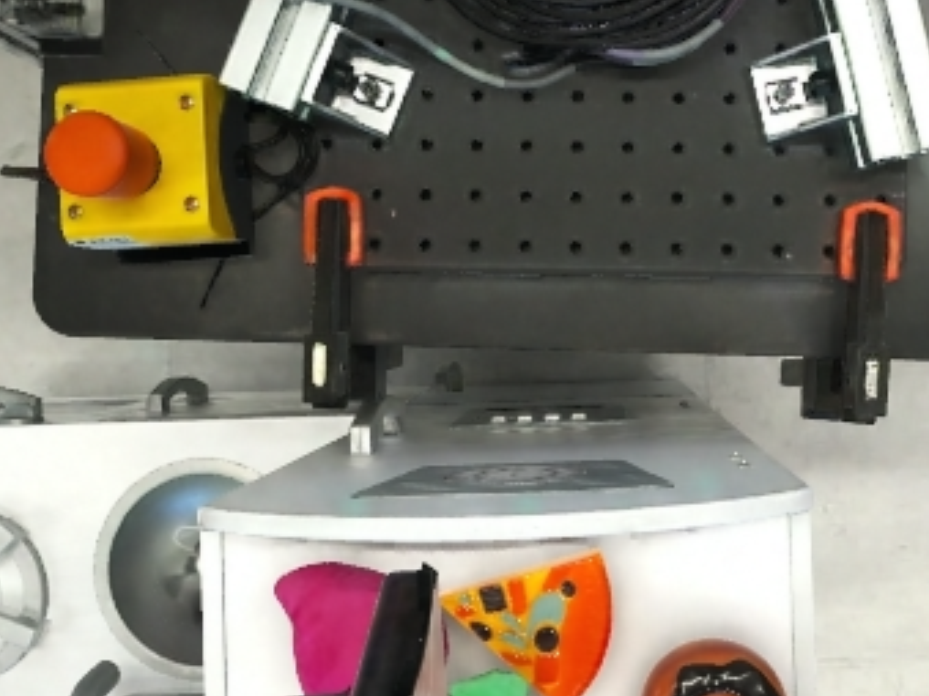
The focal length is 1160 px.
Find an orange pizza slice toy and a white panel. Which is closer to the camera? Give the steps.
Orange pizza slice toy: pixel (552, 617), depth ≈ 46.9 cm
White panel: pixel (702, 461), depth ≈ 56.6 cm
Comparison: 46.9 < 56.6
Closer to the camera: orange pizza slice toy
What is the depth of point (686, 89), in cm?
58.5
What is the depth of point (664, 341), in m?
0.596
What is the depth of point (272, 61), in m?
0.562
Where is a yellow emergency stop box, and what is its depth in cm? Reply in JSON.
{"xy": [182, 193], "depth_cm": 53.9}
